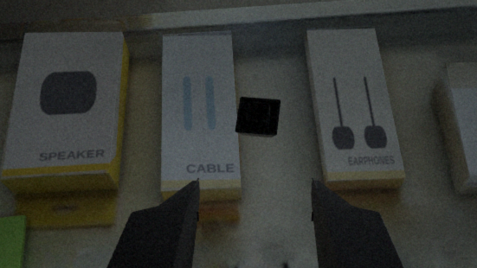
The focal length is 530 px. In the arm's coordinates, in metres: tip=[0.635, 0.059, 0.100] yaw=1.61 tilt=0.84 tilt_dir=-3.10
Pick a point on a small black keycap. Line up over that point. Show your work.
Small black keycap: at (250, 114)
Spot straight below the gripper: (254, 243)
Gap right in the image ~ -0.002 m
Gap up in the image ~ 0.057 m
Image right, in the arm's axes = (cos(yaw), sin(yaw)) = (cos(1.61), sin(1.61)) = (-0.039, 0.999)
Image up, in the arm's axes = (-sin(yaw), cos(yaw)) = (-0.999, -0.039)
Move = gap right * image right + gap up * image up = -0.002 * (-0.039, 0.999) + 0.057 * (-0.999, -0.039) = (-0.057, -0.004) m
Target = tip + move = (0.635, 0.059) + (-0.057, -0.004) = (0.578, 0.055) m
Distance to move = sqrt((-0.057)**2 + (-0.004)**2) = 0.057 m
Already lined up (within 0.02 m)? 0.057 >= 0.02, so no
